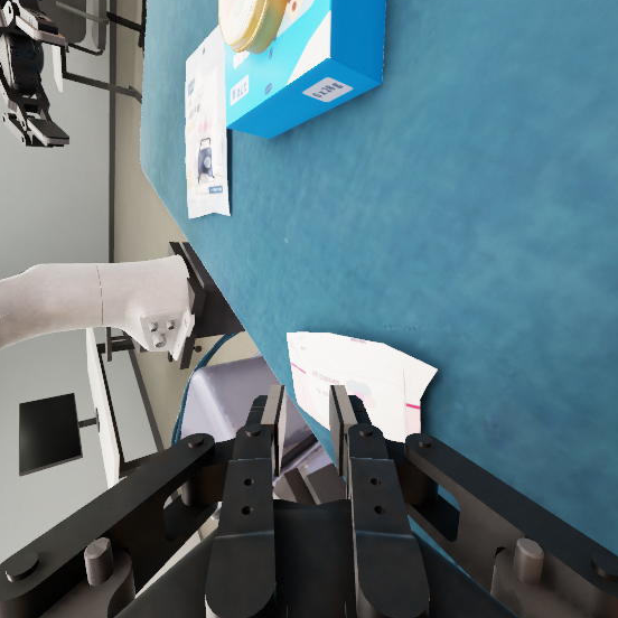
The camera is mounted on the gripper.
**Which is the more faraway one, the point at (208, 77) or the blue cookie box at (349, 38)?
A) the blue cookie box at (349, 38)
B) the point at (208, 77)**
B

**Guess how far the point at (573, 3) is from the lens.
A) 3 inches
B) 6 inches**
B

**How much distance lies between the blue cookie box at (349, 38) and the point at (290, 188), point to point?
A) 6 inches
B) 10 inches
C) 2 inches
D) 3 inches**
A

